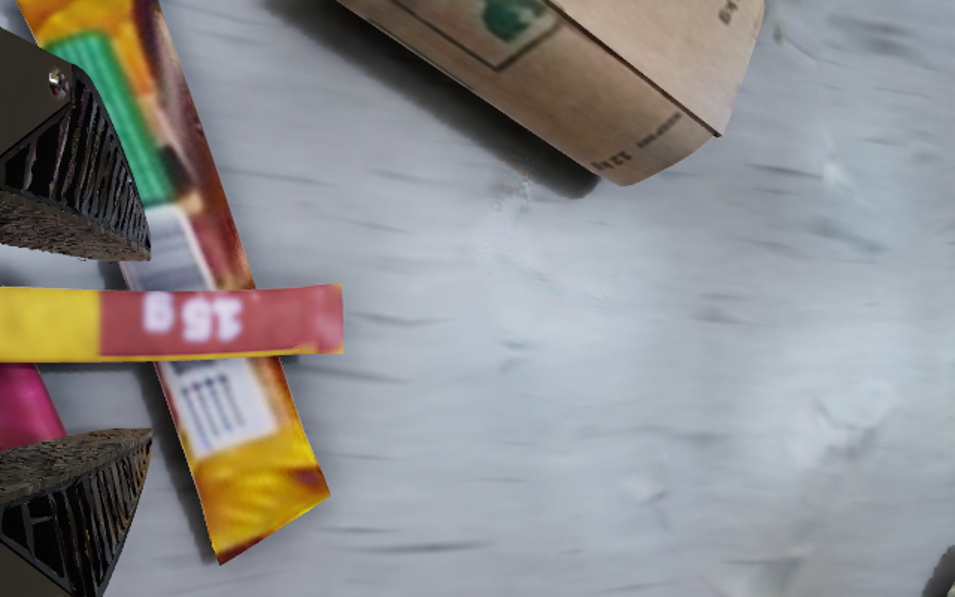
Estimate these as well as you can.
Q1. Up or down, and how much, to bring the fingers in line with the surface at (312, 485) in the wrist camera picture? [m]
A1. down by 0.040

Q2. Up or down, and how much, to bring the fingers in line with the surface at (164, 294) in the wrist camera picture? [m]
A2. up by 0.012

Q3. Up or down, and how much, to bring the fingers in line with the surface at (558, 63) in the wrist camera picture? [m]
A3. up by 0.075

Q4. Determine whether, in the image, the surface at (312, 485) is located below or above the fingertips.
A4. Below

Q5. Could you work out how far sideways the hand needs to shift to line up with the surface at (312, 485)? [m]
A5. right by 0.025

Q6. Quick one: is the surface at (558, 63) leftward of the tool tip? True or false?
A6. False

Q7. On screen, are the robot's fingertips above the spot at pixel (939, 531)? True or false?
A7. True

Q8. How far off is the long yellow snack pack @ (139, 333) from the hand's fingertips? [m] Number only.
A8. 0.024

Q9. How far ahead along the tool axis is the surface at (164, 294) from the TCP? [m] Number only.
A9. 0.026

